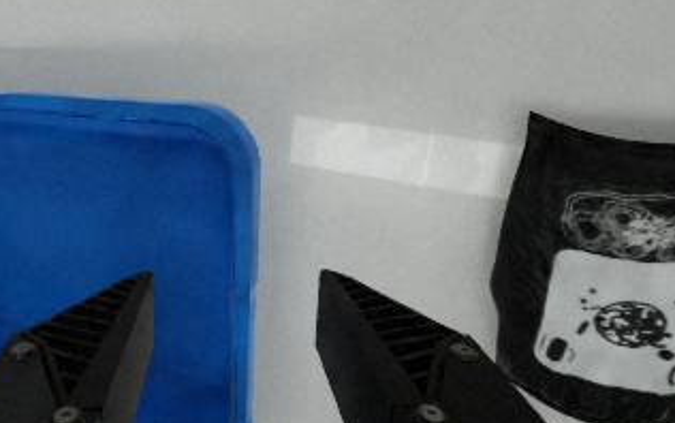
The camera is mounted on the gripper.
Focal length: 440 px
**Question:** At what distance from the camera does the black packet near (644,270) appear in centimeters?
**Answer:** The black packet near (644,270) has a depth from the camera of 21.0 cm.

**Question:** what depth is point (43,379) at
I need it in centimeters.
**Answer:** Relative to the camera, point (43,379) sits at a depth of 7.0 cm.

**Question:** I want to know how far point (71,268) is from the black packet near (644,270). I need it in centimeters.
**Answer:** The segment joining point (71,268) and the black packet near (644,270) has a length of 31.2 cm.

